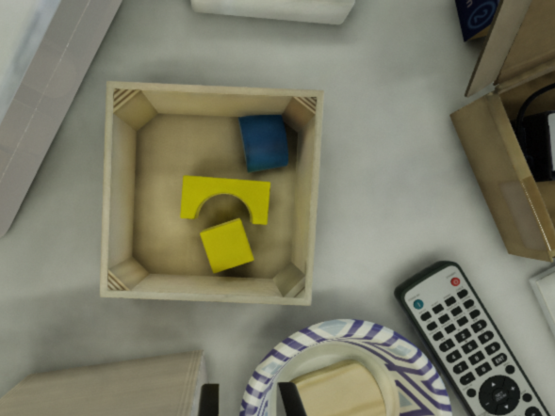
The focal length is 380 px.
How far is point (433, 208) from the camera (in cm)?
29.6
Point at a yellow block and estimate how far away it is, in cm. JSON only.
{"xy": [208, 188], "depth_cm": 26.0}
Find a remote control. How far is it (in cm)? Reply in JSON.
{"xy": [468, 326], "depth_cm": 27.9}
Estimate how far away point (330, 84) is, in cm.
29.1
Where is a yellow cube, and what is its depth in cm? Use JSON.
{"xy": [220, 252], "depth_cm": 26.3}
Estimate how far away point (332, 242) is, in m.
0.297
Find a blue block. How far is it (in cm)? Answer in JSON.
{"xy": [258, 131], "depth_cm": 27.2}
